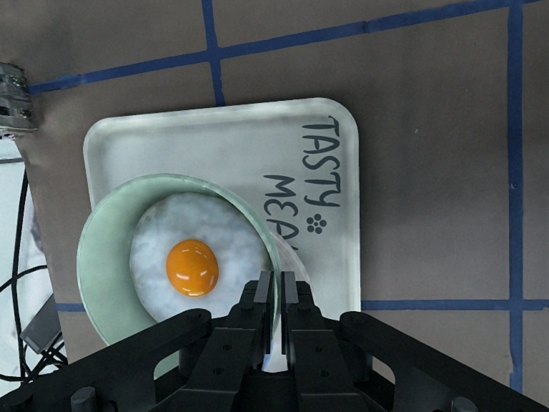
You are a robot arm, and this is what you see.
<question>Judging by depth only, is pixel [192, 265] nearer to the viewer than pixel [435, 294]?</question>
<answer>Yes.</answer>
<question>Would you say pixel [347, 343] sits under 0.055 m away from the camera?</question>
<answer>No.</answer>
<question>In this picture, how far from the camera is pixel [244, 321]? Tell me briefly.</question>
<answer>Close to 0.10 m.</answer>
